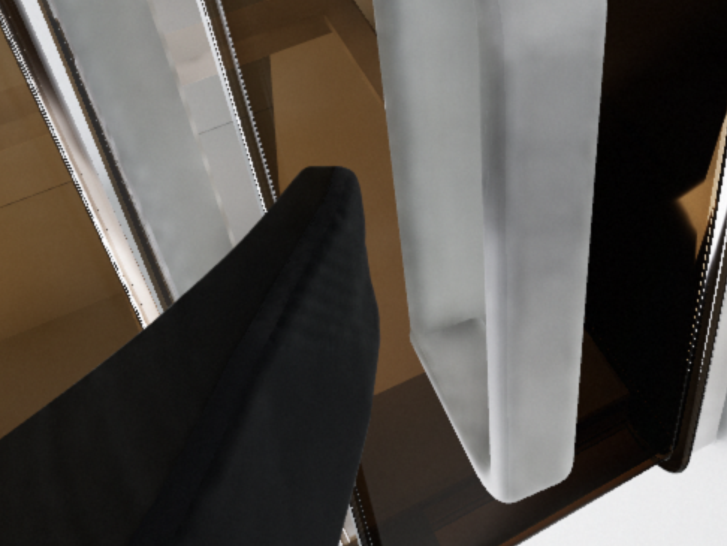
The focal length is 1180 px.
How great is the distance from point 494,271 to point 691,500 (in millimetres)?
215

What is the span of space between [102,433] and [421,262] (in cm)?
9.3

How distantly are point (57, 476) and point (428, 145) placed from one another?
8.4 cm

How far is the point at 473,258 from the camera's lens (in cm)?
17.1

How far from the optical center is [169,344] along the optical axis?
0.290 feet

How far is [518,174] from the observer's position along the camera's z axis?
10.8 cm

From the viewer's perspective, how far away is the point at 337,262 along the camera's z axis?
0.347 ft

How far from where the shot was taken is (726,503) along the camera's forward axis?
0.951ft

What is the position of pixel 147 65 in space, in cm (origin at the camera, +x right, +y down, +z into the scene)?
(-2.3, -2.2, 13.0)

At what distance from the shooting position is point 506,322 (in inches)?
5.00

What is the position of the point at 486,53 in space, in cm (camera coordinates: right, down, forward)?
(1.0, -1.9, 9.8)

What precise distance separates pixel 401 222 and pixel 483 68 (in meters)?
0.063

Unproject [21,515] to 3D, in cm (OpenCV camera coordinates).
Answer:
(-1.9, 1.3, 7.1)

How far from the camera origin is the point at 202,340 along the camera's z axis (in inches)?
3.49

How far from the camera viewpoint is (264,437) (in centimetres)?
8.7

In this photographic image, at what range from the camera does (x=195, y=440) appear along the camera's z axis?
0.076 metres
